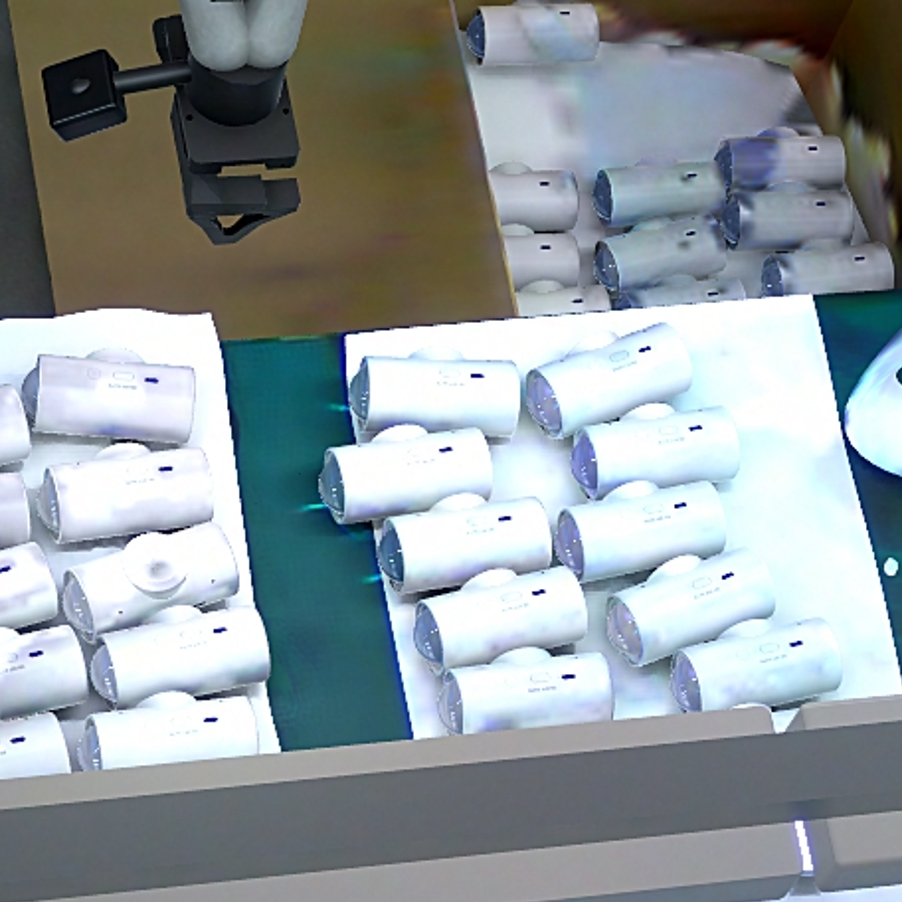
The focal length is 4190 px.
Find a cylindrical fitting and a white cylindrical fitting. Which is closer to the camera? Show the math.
Cylindrical fitting: at (800, 208), depth ~ 335.4 cm
White cylindrical fitting: at (436, 542), depth ~ 256.0 cm
Compare the depths: 256.0 < 335.4
Closer to the camera: white cylindrical fitting
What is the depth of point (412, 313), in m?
3.053
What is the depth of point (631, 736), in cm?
136.7
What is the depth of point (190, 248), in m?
3.042
